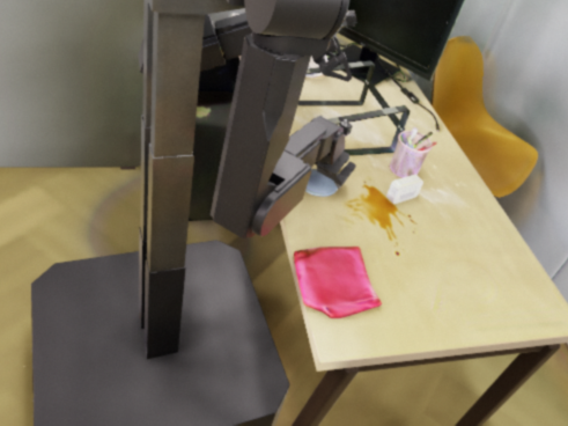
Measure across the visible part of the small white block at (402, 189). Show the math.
Actual span ≈ 9.6 cm
Edges: (386, 195), (423, 182)
Apparent span = √((423 − 386)² + (195 − 182)²) = 39 px
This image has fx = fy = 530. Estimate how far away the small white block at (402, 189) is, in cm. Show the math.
Depth = focal length × actual span ÷ apparent span = 530 × 9.6 ÷ 39 = 130.5 cm
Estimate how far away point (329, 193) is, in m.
1.254
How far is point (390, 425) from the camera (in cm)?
164.8
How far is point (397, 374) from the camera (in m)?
1.792
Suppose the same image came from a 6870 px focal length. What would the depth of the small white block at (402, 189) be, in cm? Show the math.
Depth = focal length × actual span ÷ apparent span = 6870 × 9.6 ÷ 39 = 1691.1 cm
